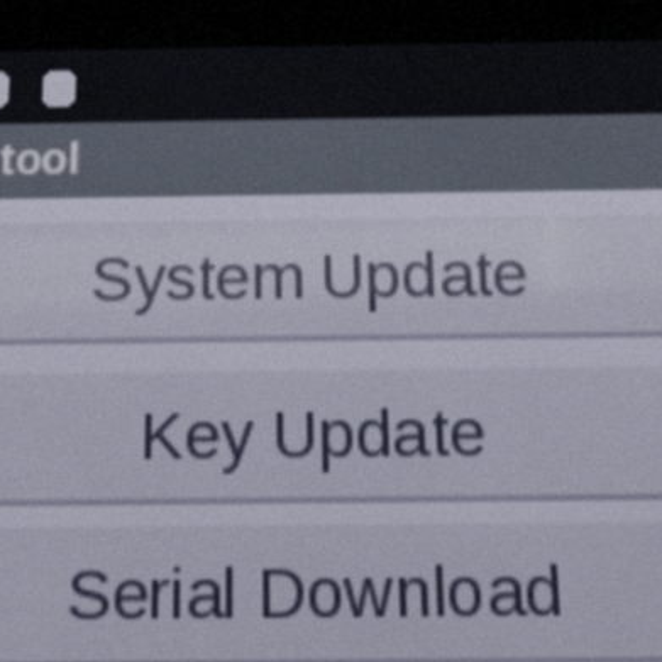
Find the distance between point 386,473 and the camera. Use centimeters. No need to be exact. 7 cm
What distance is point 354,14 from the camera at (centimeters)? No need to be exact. 7 cm
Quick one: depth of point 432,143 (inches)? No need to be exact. 3 in
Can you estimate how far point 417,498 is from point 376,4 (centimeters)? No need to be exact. 3 cm
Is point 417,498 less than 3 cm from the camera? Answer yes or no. No
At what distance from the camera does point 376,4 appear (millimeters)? 75 mm
